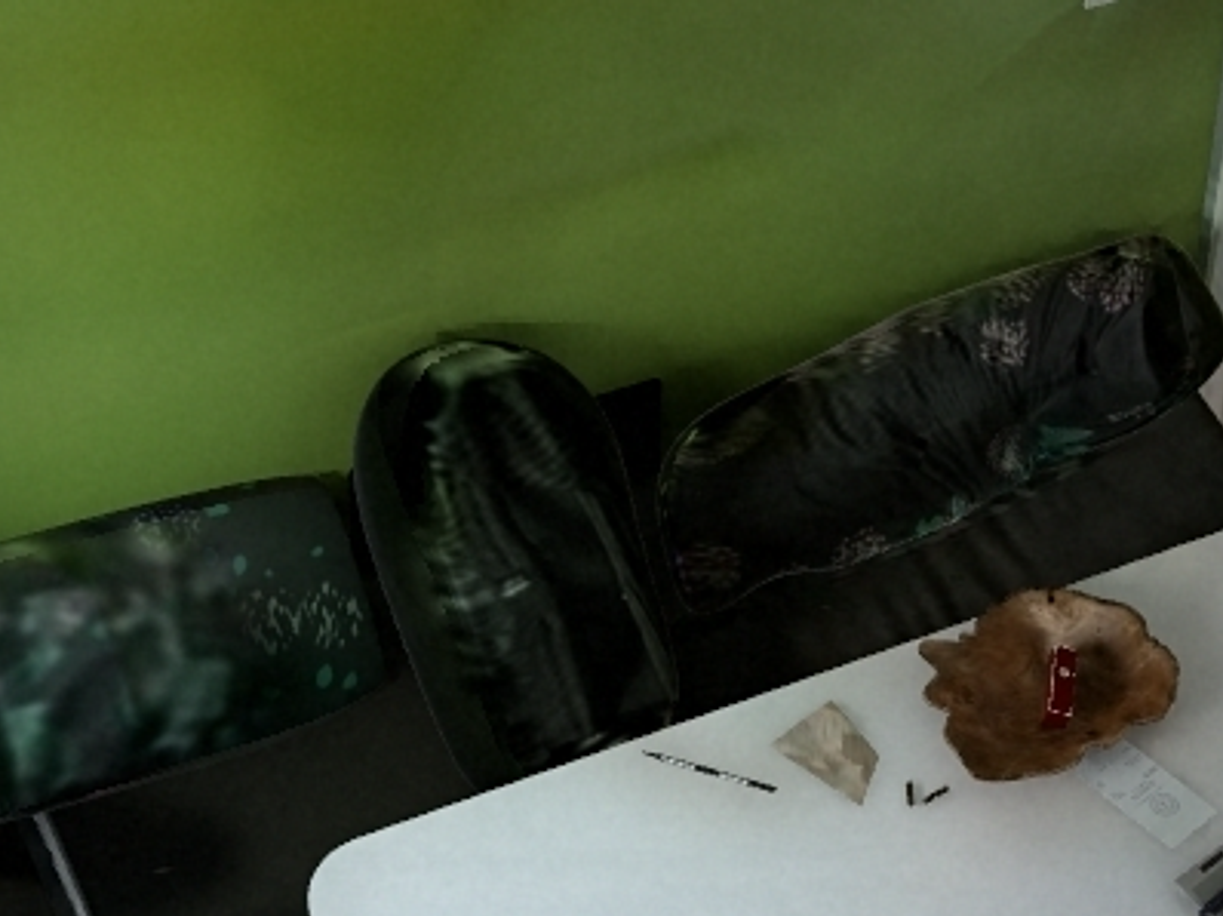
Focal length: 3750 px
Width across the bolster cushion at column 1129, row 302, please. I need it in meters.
0.27

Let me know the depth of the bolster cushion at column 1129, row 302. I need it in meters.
4.91

